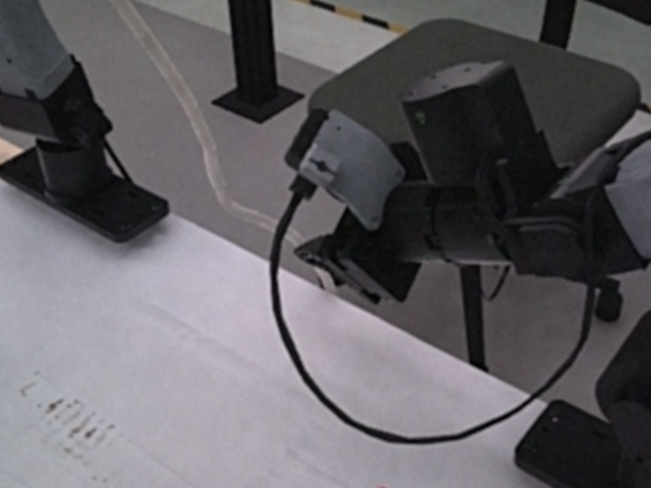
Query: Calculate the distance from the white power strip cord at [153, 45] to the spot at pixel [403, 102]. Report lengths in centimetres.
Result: From the white power strip cord at [153, 45] to the spot at pixel [403, 102] it is 15.6cm.
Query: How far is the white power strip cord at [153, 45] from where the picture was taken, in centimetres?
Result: Relative to the camera, the white power strip cord at [153, 45] sits at a depth of 55.3cm.
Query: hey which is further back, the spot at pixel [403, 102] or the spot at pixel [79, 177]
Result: As for the spot at pixel [403, 102] and the spot at pixel [79, 177], the farther away is the spot at pixel [79, 177].
